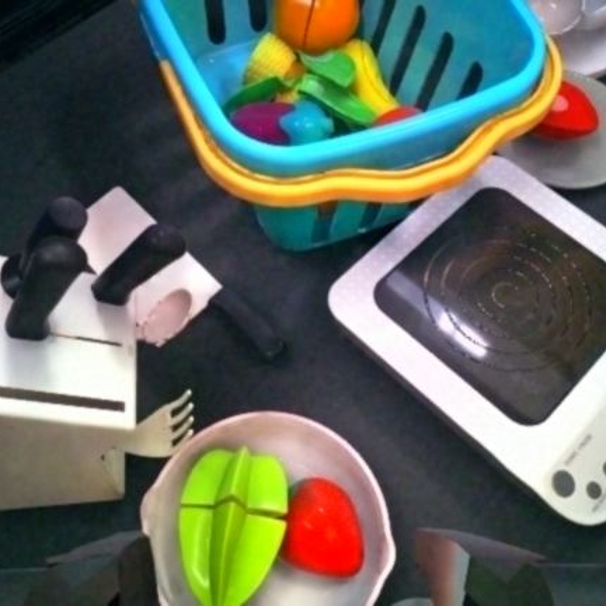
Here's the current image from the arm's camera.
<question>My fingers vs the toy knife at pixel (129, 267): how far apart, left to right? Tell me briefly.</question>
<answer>Best guess: 0.062 m left.</answer>
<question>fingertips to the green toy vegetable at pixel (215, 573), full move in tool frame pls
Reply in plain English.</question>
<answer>0.032 m left, 0.065 m down and 0.138 m forward, relative to the hand.</answer>
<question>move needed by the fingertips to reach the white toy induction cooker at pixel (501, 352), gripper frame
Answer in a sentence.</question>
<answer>Shift 0.113 m right, 0.026 m up and 0.202 m forward.</answer>
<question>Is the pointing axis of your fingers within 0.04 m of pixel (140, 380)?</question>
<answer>Nope.</answer>
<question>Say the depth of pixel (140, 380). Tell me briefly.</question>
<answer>Looks like 0.426 m.</answer>
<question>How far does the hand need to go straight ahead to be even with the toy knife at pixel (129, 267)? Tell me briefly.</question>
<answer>About 0.106 m along the axis.</answer>
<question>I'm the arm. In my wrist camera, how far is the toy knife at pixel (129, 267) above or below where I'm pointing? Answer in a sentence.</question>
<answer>Go 0.072 m up.</answer>
